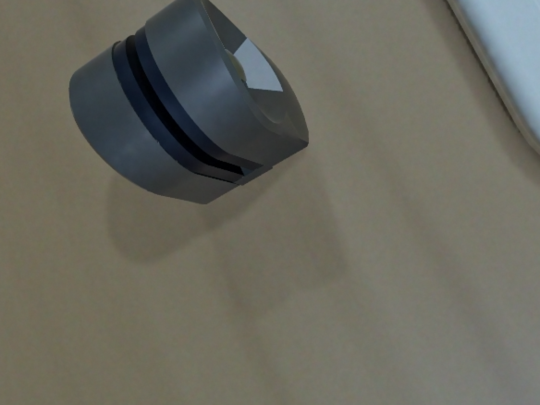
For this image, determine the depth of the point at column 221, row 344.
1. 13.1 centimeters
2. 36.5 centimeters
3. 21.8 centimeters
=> 1
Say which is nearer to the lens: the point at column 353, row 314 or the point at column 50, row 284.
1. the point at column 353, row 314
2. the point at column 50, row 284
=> 1
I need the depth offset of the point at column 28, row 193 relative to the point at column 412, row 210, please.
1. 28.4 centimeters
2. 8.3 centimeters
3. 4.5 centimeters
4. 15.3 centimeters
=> 3
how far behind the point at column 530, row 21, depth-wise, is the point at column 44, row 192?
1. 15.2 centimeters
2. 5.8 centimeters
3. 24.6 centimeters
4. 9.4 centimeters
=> 2
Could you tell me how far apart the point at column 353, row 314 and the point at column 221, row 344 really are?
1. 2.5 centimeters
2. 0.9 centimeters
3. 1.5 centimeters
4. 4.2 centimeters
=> 4
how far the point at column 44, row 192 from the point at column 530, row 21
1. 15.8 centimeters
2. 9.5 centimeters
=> 1
